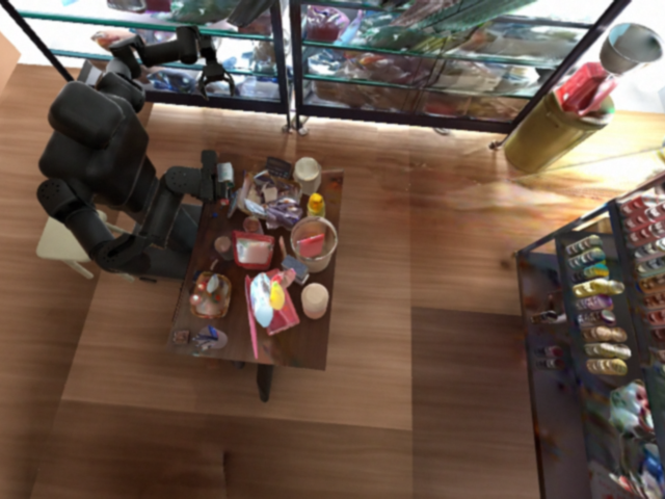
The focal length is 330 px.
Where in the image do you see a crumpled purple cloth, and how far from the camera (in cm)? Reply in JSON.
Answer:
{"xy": [283, 208], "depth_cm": 132.4}

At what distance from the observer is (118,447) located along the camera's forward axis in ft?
5.719

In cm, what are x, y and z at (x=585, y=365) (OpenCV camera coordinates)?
(120.4, 55.3, 161.8)

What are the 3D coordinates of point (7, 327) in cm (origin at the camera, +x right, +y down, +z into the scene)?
(-197.4, 47.6, 190.6)

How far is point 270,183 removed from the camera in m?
1.388

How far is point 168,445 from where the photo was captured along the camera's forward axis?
5.781 feet

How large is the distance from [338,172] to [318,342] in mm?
769

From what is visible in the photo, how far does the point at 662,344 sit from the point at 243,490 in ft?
6.570

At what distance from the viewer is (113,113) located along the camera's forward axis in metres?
0.939

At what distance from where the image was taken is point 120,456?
1.729 m

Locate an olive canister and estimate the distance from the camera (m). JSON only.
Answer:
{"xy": [560, 124], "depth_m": 2.010}

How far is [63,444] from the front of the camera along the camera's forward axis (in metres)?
1.731

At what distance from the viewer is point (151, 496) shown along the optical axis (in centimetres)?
168.2

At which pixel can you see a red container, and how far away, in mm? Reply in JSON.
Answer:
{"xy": [261, 246], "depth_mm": 1272}

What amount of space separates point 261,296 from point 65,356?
1.646 meters

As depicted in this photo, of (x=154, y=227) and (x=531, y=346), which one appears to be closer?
(x=154, y=227)

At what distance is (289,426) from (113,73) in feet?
6.019

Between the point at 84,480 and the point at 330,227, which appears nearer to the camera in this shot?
the point at 330,227

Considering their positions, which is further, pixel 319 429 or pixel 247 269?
pixel 319 429

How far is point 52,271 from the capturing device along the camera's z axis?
6.670 ft
